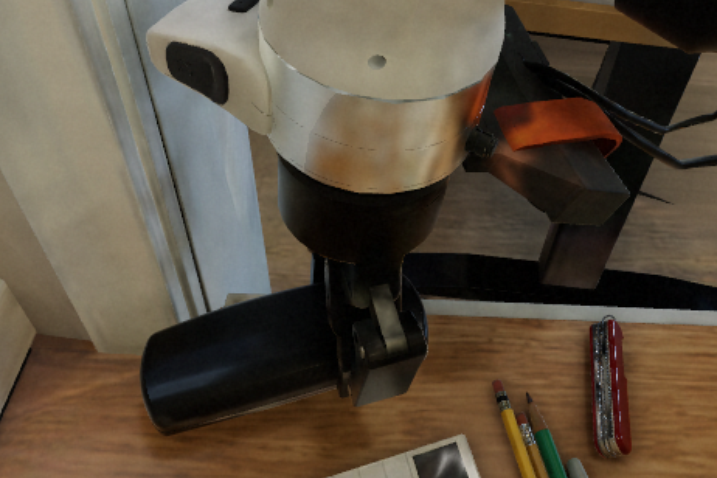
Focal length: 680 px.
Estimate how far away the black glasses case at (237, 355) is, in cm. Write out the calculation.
Physical size ≈ 6.1 cm
Opposite edges: (224, 307), (254, 412)
Size in the image = √((254 - 224)² + (412 - 307)²) = 109 px
Distance from the camera = focal length × physical size / size in the image = 680 × 6.1 / 109 = 38.1 cm
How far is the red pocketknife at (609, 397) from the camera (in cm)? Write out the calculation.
Physical size ≈ 8.9 cm
Opposite edges: (603, 318), (614, 457)
Size in the image = √((614 - 603)² + (457 - 318)²) = 139 px
Distance from the camera = focal length × physical size / size in the image = 680 × 8.9 / 139 = 43.5 cm
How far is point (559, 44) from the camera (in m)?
1.98
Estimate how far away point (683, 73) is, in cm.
89.6
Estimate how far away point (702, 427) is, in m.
0.44
